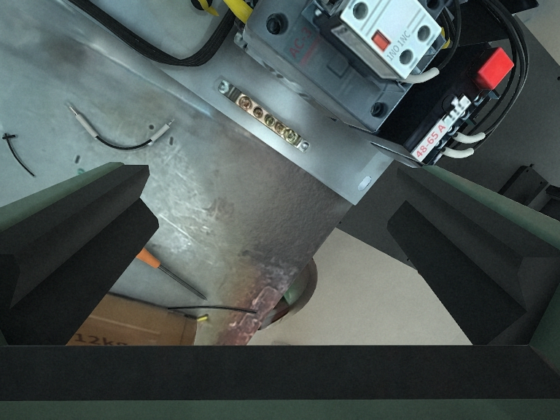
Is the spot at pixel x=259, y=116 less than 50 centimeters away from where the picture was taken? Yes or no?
Yes.
